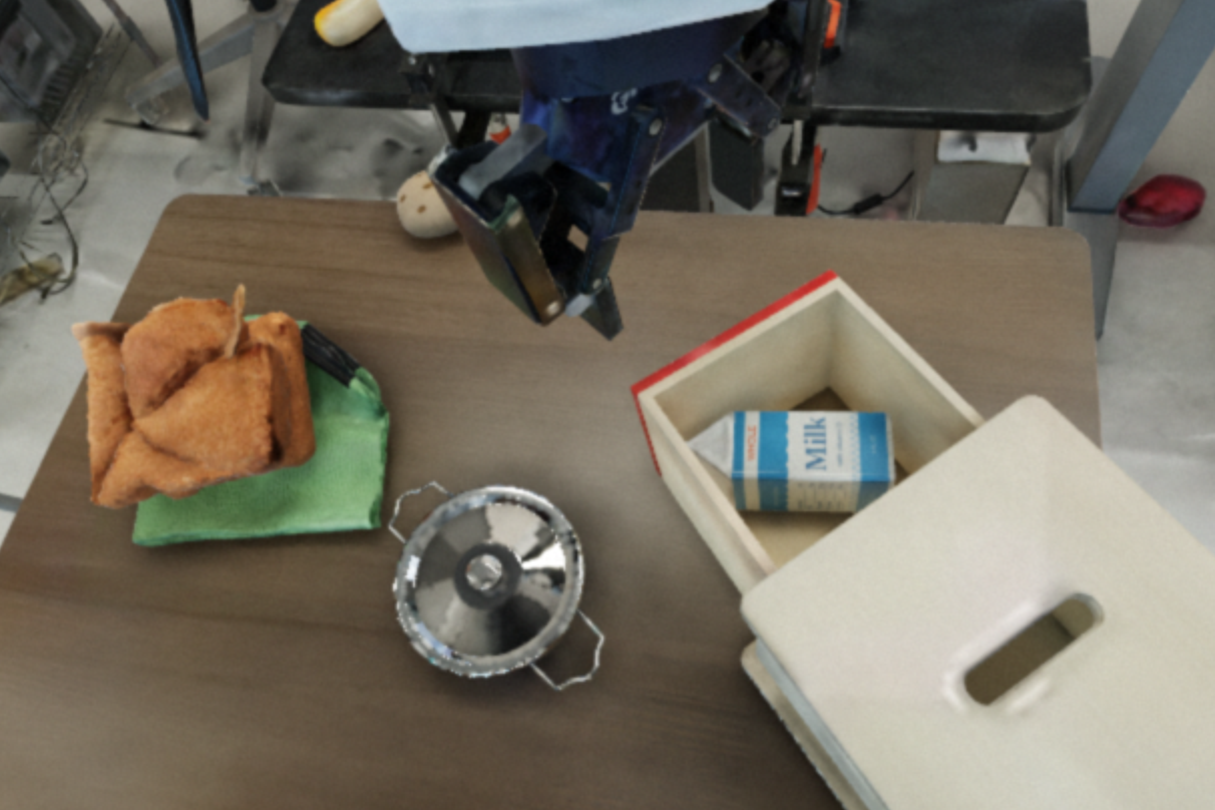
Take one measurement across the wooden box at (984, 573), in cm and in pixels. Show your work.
Physical span ≈ 18.3 cm
Endpoints: (790, 733), (1118, 465)
Span in the image = √((1118 - 790)² + (733 - 465)²) = 424 px
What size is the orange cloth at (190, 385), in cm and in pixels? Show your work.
Physical span ≈ 10.3 cm
Endpoints: (176, 298), (206, 484)
Span in the image = √((206 - 176)² + (484 - 298)²) = 188 px
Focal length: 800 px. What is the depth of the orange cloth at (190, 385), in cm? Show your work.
Depth = focal length · physical span / span in the image = 800 · 10.3 / 188 = 43.8 cm
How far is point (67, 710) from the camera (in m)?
0.445
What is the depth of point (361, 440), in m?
0.468
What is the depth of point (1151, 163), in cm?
131.4
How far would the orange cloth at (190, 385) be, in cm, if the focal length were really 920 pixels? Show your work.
Depth = focal length · physical span / span in the image = 920 · 10.3 / 188 = 50.4 cm
